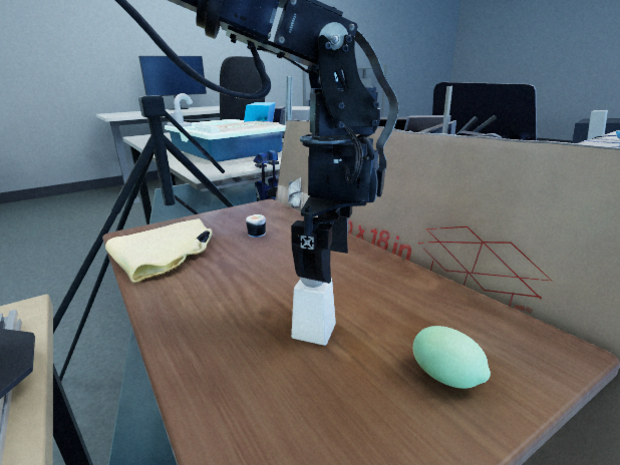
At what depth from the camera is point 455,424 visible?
0.834 ft

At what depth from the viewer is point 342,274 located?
0.46 metres

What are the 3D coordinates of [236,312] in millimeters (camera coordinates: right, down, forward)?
(-80, 87, 380)

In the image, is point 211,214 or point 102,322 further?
point 102,322

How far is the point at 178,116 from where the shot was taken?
117.3 cm

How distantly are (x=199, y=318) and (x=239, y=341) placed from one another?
0.203ft

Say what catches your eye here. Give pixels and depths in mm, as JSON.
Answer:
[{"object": "yellow folded cloth", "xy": [167, 243], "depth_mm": 512}, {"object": "white shaker", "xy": [306, 304], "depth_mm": 321}]

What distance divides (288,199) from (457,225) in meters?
0.36

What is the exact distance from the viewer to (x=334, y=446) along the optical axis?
9.32 inches

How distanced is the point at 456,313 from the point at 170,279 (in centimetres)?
34.0

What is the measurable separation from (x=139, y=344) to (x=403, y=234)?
1.171 feet

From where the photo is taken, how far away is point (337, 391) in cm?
28.0

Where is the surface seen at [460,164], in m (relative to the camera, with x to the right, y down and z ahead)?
(0.178, -0.079, 0.440)

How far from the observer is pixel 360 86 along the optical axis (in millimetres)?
245

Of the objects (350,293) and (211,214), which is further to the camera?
(211,214)

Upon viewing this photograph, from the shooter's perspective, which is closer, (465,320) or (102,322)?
(465,320)

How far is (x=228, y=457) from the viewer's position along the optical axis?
22.8 centimetres

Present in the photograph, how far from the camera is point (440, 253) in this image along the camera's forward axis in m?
0.46
